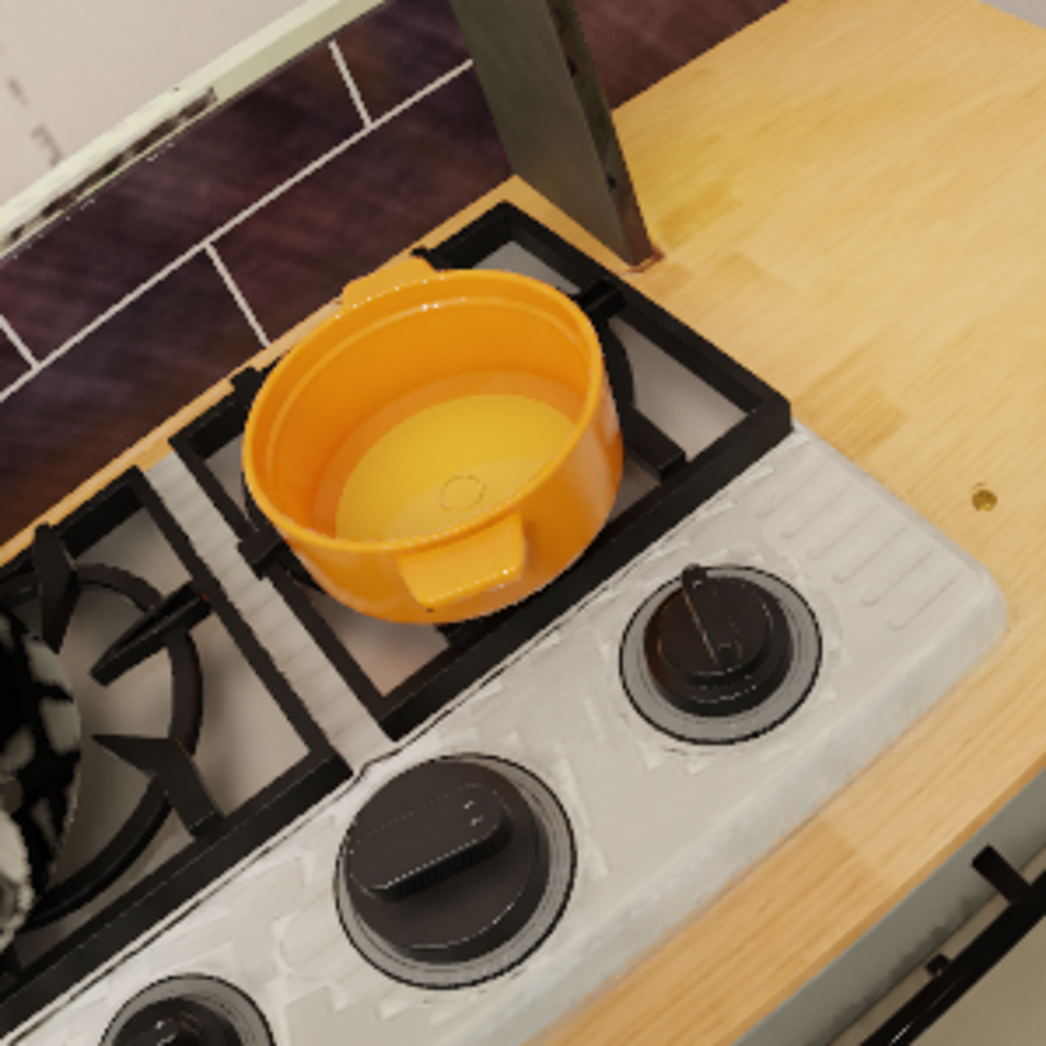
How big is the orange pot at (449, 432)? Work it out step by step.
Real size: about 9.2 cm
Edge pixels: (309, 573), (577, 306)
Size in the image = sqrt((577 - 309)^2 + (573 - 306)^2) = 378 px
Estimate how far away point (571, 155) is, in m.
0.395
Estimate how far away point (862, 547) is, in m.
0.309
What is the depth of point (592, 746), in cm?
30.1
